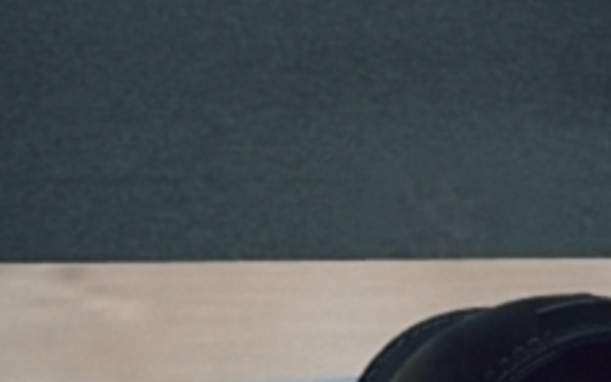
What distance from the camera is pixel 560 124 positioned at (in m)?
1.176

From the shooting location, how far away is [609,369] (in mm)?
138

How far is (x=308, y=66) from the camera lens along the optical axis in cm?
123.2

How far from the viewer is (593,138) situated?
1165 mm

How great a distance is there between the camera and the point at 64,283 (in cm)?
37.4

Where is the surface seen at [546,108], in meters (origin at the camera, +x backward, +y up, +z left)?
(-1.187, 0.144, -0.428)

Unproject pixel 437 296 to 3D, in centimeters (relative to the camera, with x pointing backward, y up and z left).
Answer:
(-36.2, -5.8, -7.2)

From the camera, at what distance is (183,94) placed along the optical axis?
4.015 ft

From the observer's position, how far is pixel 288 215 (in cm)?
114.5

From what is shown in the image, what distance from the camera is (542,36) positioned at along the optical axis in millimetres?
1233

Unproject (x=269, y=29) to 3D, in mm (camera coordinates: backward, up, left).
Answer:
(-1258, 283, 58)

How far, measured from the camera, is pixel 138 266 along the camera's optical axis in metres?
0.375
